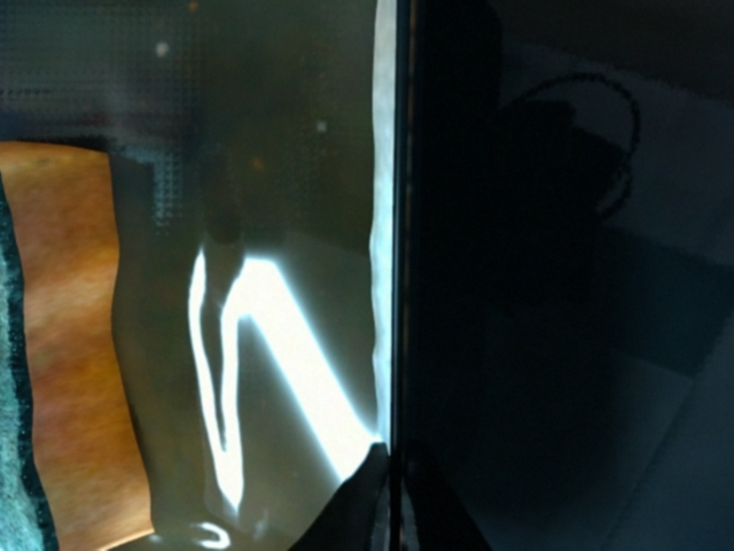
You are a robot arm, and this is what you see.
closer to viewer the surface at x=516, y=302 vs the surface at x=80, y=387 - The surface at x=80, y=387.
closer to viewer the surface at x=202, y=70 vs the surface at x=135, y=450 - The surface at x=202, y=70.
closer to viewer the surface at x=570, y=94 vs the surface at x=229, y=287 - The surface at x=229, y=287.
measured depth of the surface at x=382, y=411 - 111 mm.
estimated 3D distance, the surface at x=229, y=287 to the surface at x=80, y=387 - 41 mm.
